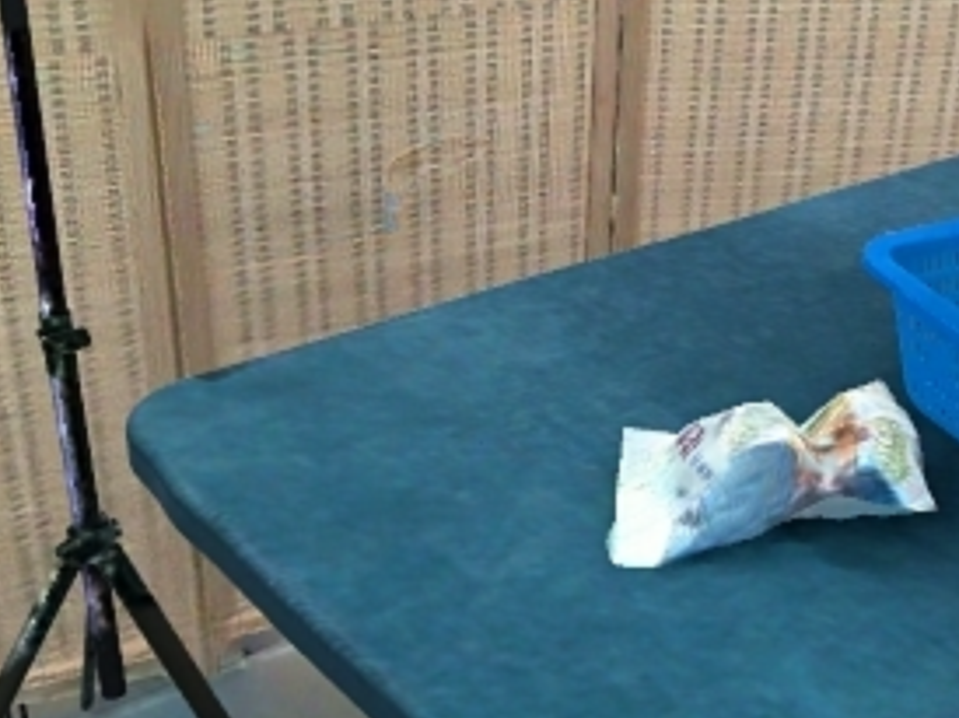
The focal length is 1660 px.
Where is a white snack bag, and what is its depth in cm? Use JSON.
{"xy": [873, 474], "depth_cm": 90.6}
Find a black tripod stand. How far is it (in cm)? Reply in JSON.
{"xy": [99, 646], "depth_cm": 149.5}
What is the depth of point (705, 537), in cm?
90.6
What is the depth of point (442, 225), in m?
1.811
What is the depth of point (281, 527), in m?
0.901
